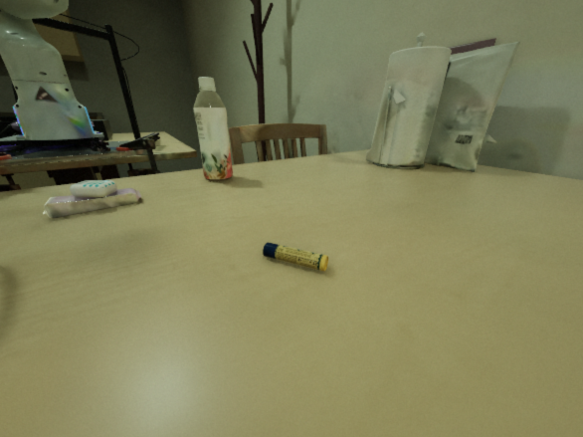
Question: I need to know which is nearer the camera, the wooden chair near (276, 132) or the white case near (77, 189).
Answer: white case

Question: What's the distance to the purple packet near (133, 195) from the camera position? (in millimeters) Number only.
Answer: 396

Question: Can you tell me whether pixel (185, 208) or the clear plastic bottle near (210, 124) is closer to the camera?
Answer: pixel (185, 208)

